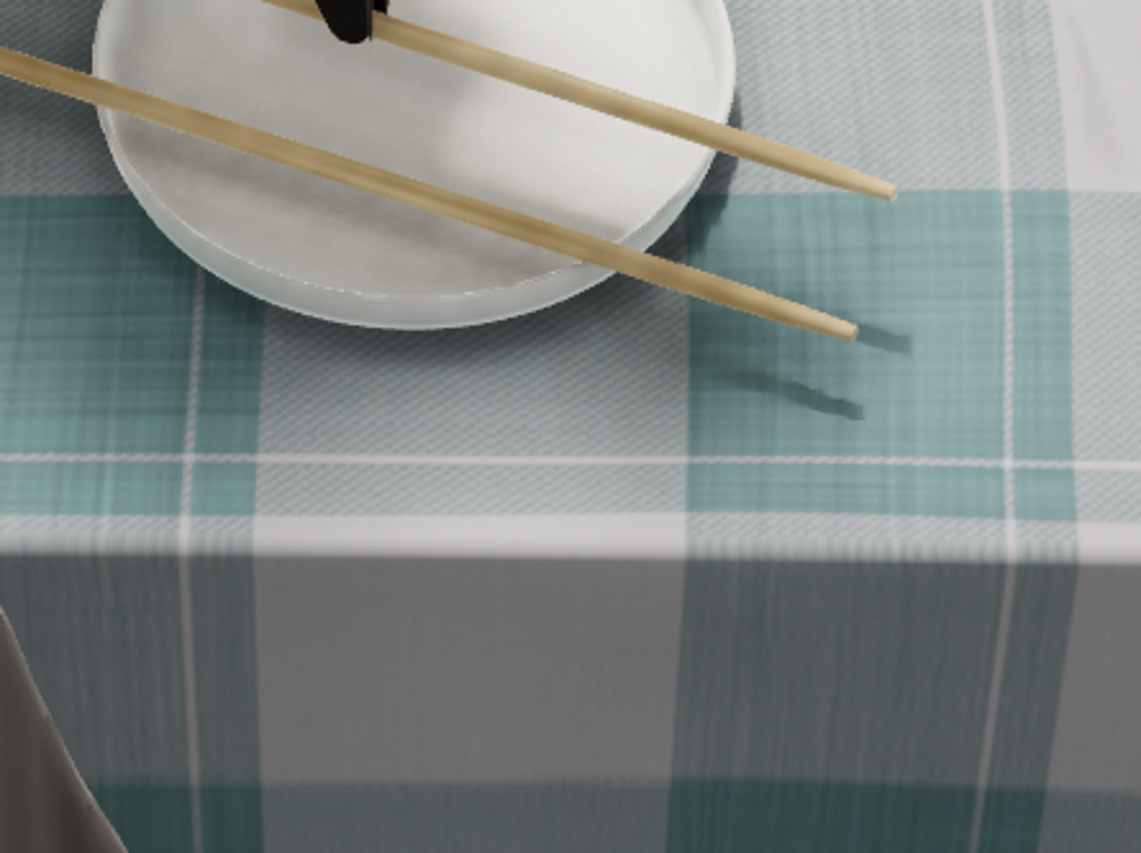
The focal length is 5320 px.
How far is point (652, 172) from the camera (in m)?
1.005
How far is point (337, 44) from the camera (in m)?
1.025
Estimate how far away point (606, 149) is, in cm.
100.8
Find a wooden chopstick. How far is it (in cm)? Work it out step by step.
Pixel: (388, 34)
Edges: (371, 23), (897, 195)
Apparent size = sqrt((897 - 371)^2 + (195 - 23)^2) = 553 px
Actual size ≈ 10.4 cm
Distance from the camera = focal length * actual size / apparent size = 5320 * 10.4 / 553 = 100.1 cm
